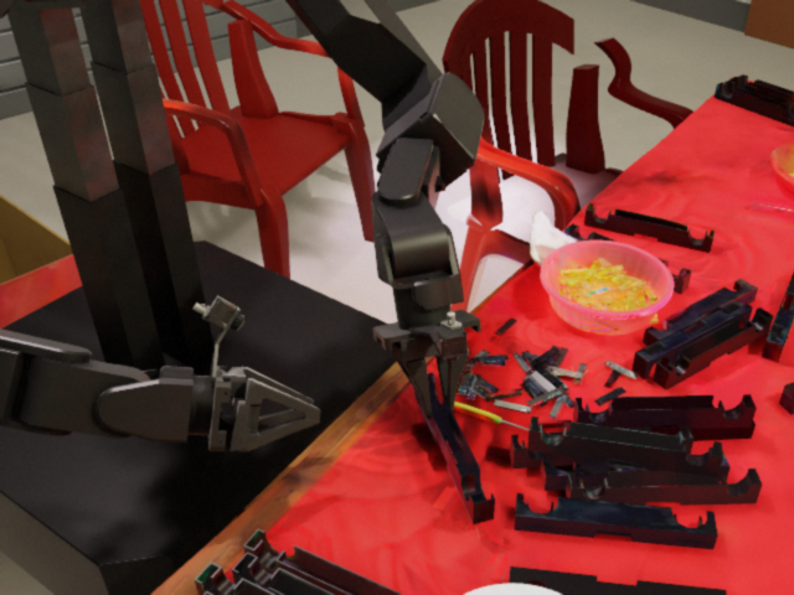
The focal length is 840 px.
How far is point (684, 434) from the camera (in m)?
0.908
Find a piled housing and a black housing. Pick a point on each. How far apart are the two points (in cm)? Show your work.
Piled housing: pixel (701, 490), depth ≈ 83.6 cm
Black housing: pixel (463, 467), depth ≈ 85.6 cm
Gap in the image plane ≈ 23.8 cm
Depth gap = 85.6 - 83.6 = 2.0 cm
Straight-line distance = √(gap in the image plane² + depth gap²) = √(23.8² + 2.0²) = 23.9 cm
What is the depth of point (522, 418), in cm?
94.4
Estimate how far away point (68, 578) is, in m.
1.167
